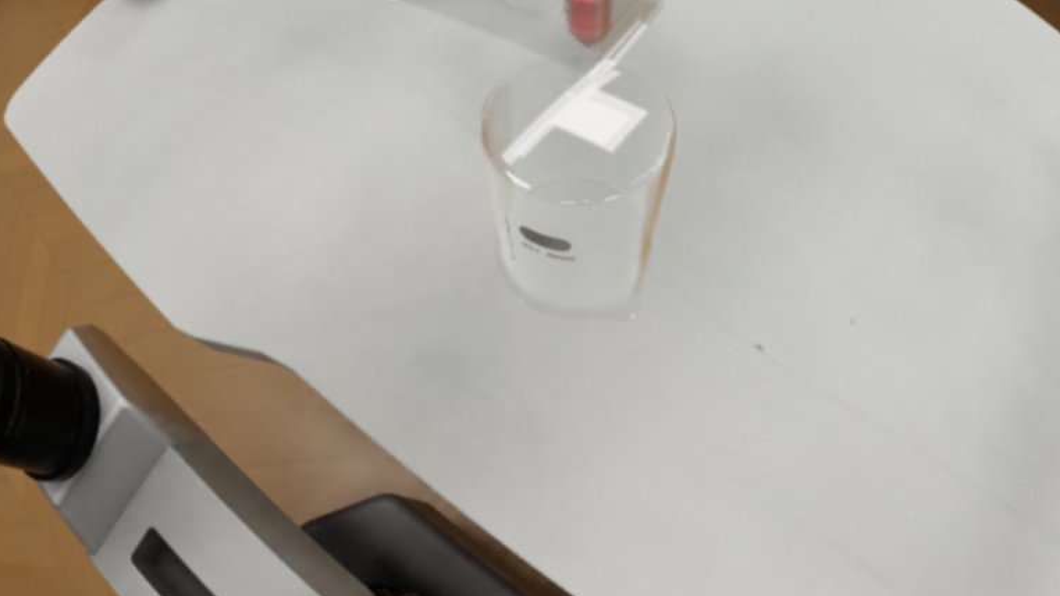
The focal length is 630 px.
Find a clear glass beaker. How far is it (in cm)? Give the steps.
Position in the image: (596, 231)
Edge pixels: (487, 178), (663, 190)
Size in pixels = √((663 - 487)² + (190 - 178)²) = 176 px
Physical size ≈ 6.2 cm
Distance = focal length × physical size / size in pixels = 630 × 6.2 / 176 = 22.2 cm
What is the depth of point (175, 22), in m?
0.372
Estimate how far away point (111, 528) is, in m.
0.375
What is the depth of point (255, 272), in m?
0.307
